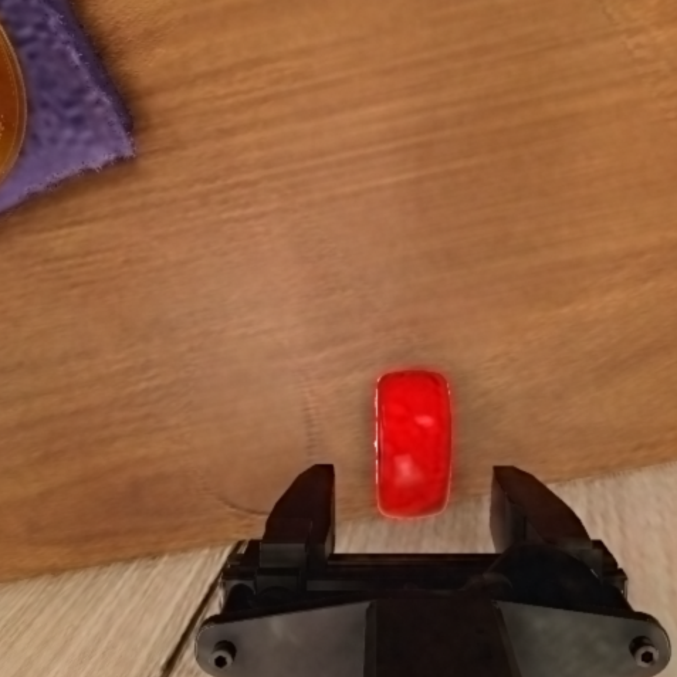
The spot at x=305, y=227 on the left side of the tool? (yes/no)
Yes.
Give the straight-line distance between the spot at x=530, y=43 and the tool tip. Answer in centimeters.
Close to 15.3 centimeters.
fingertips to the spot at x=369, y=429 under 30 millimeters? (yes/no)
No.
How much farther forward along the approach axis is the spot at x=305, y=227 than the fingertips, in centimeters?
It's 2.2 centimeters.
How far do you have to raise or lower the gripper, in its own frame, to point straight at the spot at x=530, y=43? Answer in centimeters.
Move the gripper 14.8 centimeters up.
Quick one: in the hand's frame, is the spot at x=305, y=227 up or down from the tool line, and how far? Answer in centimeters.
It's 8.9 centimeters up in the gripper's frame.
